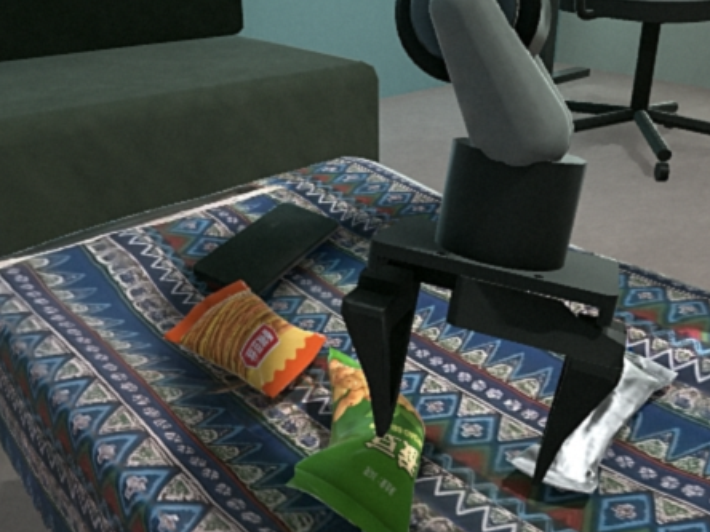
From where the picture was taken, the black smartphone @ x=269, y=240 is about 28.7 inches away.
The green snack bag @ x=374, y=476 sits 16.3 inches from the camera.
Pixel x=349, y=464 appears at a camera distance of 16.2 inches.
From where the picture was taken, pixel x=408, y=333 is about 14.4 inches away.
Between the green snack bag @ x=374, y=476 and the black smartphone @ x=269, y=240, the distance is 14.1 inches.
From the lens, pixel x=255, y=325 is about 21.8 inches away.
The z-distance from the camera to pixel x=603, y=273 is 12.3 inches.
